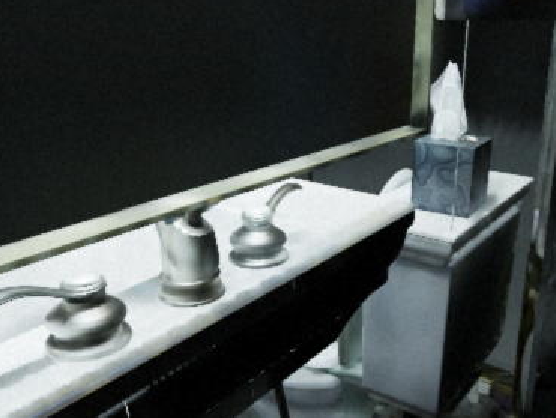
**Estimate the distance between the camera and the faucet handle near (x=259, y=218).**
63.5 centimeters

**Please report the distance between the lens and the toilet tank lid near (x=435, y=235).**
100.5 centimeters

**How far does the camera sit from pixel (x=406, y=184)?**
129.6 centimeters

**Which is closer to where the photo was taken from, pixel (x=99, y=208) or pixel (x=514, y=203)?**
pixel (x=99, y=208)

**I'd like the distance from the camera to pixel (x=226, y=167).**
52.1 centimeters

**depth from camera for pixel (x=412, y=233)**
103.2 centimeters

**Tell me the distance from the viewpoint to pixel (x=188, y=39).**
46.4 centimeters

